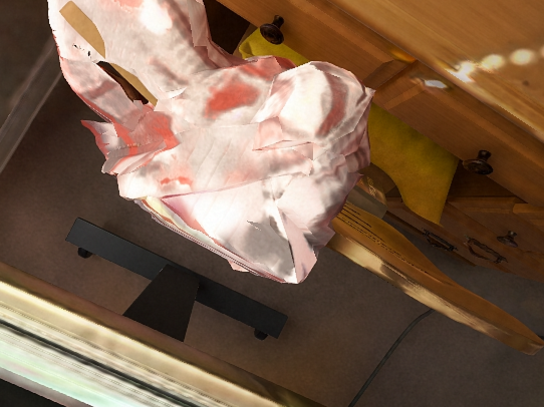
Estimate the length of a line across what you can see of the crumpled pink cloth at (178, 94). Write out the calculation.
Actual size ≈ 21.8 cm
Edge pixels: (48, 5), (343, 208)
Size in pixels = √((343 - 48)² + (208 - 5)²) = 358 px
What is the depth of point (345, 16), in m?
0.31
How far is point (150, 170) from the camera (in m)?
0.21
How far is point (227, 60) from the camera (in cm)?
22.3
